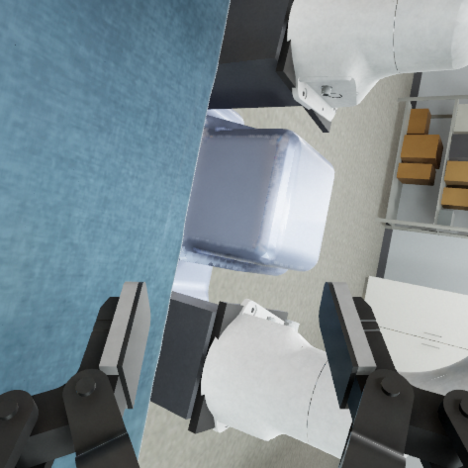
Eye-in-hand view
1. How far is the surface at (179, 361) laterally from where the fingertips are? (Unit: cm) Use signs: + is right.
-6.6
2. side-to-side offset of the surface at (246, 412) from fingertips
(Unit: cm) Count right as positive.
2.2
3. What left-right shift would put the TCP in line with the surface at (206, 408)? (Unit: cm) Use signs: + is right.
-3.0
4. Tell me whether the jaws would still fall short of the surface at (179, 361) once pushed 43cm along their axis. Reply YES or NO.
NO
